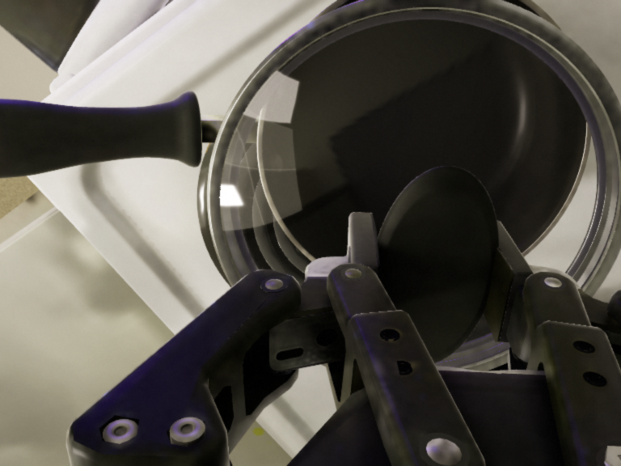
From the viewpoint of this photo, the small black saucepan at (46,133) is 22.0 cm away.
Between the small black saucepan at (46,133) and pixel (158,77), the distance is 9.5 cm.
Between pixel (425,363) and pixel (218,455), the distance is 3.6 cm.
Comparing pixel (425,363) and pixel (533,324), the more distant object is pixel (533,324).
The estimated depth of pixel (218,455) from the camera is 8.1 cm.
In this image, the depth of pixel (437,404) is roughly 8.2 cm.
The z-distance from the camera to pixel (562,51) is 16.1 cm.
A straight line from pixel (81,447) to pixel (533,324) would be 8.7 cm long.
